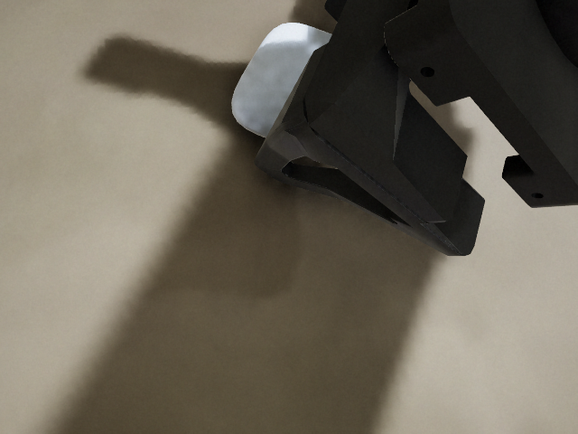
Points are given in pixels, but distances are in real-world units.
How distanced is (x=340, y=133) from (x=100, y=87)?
0.449 ft

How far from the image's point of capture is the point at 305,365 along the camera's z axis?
141 mm

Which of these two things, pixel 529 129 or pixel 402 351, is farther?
pixel 402 351

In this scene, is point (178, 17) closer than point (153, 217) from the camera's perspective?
No

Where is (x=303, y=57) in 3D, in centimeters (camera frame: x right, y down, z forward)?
(0.6, -6.5, 16.5)

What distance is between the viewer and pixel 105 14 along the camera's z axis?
0.190 m

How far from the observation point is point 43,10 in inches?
7.59

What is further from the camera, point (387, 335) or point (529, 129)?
point (387, 335)

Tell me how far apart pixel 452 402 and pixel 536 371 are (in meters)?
0.037

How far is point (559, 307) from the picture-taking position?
0.161m

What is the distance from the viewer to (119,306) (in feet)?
0.469

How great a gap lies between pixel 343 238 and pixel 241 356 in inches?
2.25

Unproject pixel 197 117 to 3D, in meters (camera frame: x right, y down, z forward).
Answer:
(-0.038, -0.041, 0.170)

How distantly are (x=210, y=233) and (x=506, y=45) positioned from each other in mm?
112

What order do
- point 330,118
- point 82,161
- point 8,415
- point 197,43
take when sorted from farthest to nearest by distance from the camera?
point 197,43
point 82,161
point 8,415
point 330,118

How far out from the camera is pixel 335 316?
0.482 feet

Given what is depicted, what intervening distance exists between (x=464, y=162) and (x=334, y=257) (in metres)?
0.065

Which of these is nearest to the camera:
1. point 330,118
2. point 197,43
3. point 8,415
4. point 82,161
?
point 330,118

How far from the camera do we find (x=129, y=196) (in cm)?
15.6

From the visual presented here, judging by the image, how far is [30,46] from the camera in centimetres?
18.3

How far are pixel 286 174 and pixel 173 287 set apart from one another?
0.058 metres

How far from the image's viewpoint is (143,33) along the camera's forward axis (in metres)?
0.186

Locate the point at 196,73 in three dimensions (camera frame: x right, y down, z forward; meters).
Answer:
(-0.041, -0.063, 0.178)
